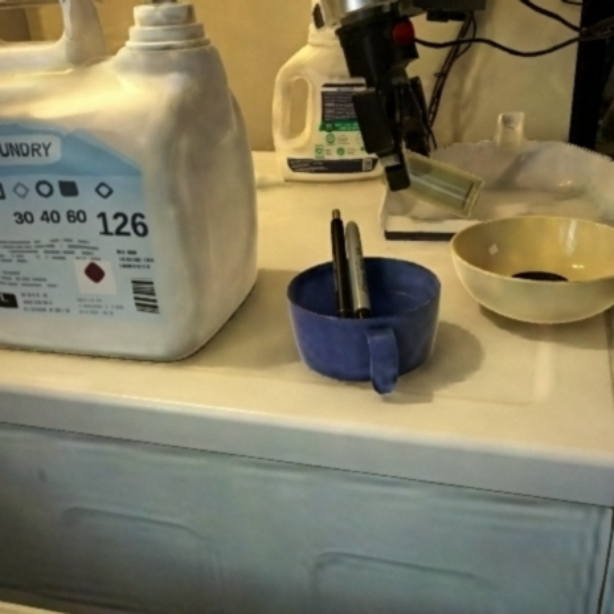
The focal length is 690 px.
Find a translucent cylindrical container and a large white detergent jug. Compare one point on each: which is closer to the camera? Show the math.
Translucent cylindrical container: pixel (453, 181), depth ≈ 71.0 cm
Large white detergent jug: pixel (102, 195), depth ≈ 44.6 cm
Compare the depths: 44.6 < 71.0
Answer: large white detergent jug
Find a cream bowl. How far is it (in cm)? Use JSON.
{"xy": [500, 249], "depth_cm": 58.7}
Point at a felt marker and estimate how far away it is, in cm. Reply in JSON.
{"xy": [355, 271], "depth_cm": 49.9}
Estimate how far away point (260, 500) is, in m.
0.456
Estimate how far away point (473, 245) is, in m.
0.572
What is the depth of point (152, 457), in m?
0.465
